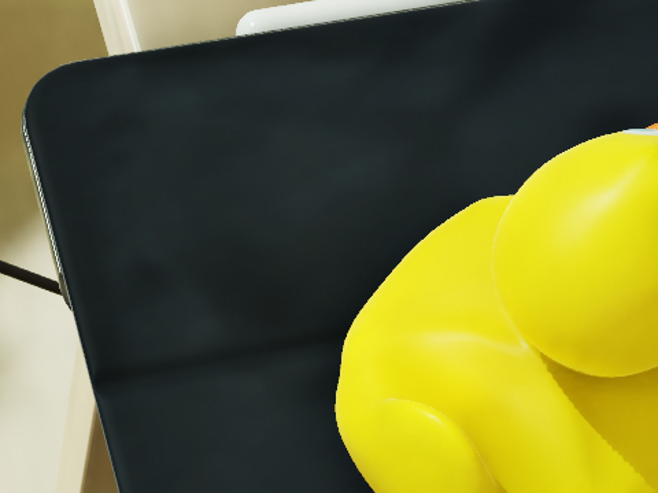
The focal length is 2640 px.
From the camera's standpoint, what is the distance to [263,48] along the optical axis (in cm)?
46.5

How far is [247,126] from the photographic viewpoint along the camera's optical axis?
0.457m

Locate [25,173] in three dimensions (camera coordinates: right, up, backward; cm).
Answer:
(-11.6, 2.8, -100.4)

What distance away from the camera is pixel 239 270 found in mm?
443

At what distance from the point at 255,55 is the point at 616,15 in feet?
0.221

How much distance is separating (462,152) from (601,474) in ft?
0.257

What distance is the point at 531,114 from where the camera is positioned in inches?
18.37

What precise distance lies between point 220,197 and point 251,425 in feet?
0.141

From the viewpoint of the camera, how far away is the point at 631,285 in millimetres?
381

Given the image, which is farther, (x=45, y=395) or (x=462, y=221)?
(x=45, y=395)

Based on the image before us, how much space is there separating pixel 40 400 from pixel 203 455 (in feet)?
1.772

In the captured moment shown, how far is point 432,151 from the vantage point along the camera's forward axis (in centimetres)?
46.0

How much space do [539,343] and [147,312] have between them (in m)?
0.076

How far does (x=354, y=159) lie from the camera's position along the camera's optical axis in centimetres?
45.7

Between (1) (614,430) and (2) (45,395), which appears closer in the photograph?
(1) (614,430)

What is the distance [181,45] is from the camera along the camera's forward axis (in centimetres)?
46.4

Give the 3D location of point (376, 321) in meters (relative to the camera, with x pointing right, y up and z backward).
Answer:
(0.007, -0.012, -0.416)

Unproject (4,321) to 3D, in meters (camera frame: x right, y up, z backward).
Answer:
(-0.120, -0.028, -0.972)

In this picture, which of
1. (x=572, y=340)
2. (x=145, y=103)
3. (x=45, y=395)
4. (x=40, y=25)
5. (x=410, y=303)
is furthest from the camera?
(x=40, y=25)

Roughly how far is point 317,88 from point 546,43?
0.143 ft

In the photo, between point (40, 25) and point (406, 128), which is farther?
point (40, 25)

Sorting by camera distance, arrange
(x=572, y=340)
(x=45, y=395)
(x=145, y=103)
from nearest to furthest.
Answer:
(x=572, y=340), (x=145, y=103), (x=45, y=395)

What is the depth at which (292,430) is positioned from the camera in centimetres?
43.0
